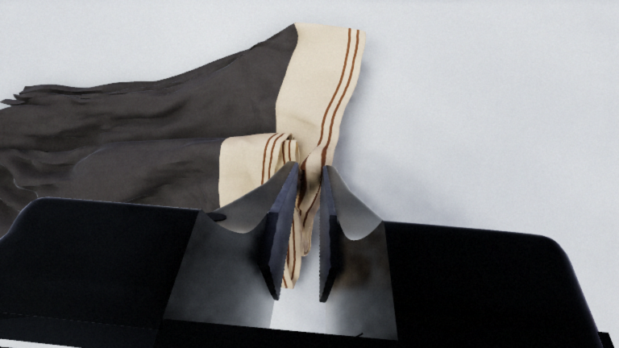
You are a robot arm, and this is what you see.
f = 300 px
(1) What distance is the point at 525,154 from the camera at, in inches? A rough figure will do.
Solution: 8 in, roughly.
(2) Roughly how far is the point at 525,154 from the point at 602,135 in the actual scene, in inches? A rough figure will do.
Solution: 2 in or so.
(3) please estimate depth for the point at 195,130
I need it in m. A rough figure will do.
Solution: 0.19 m or so.
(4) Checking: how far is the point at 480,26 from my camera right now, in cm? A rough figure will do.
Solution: About 19 cm.
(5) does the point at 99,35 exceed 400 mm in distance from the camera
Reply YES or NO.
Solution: NO
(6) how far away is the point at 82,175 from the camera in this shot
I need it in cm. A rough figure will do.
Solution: That's 18 cm.
